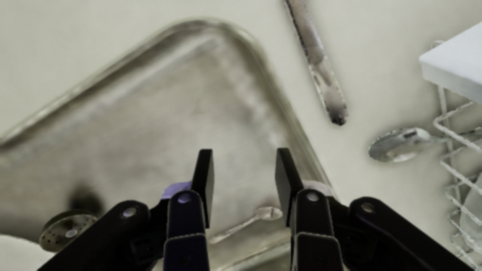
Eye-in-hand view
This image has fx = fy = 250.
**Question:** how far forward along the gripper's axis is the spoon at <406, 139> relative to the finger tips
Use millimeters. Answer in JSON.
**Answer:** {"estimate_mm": 73}

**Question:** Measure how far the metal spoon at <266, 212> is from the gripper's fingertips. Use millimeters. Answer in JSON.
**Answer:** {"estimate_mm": 332}

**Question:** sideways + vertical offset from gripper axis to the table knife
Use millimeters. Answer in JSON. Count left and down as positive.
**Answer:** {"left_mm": -50, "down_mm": -46}

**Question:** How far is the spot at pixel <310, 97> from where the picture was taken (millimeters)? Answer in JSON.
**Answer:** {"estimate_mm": 194}

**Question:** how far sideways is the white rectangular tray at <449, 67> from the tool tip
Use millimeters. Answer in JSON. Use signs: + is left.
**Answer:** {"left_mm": -103}

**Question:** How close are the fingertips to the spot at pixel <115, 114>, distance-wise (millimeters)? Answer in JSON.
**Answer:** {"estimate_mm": 257}

